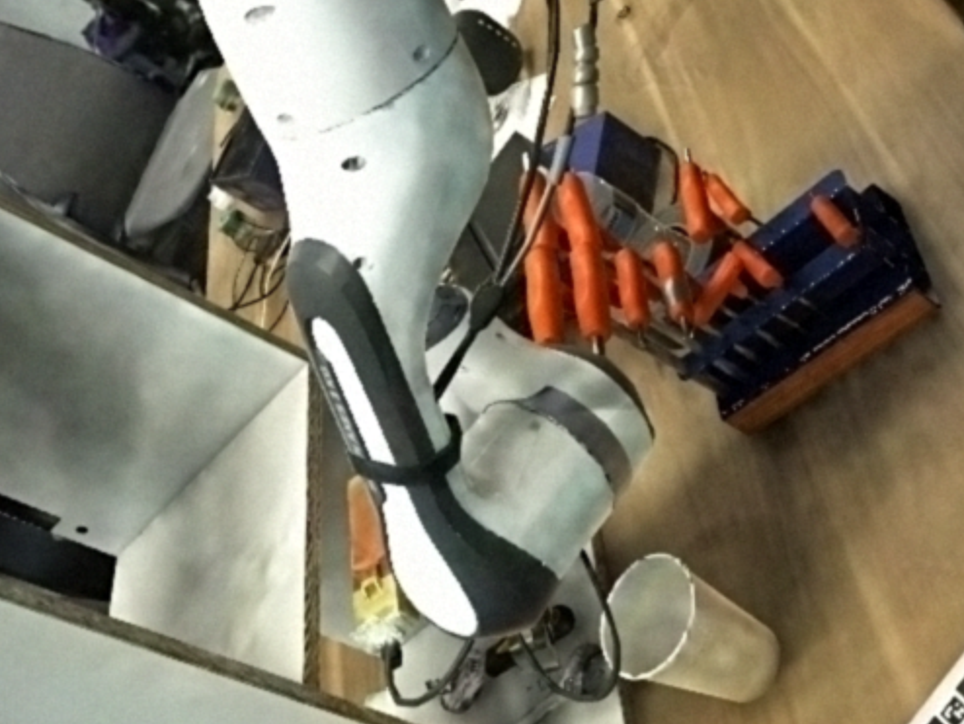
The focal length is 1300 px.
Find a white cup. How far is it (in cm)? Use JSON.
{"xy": [658, 633], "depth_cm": 95.1}
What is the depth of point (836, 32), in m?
1.21
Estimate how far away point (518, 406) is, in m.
0.75
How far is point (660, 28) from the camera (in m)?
1.46
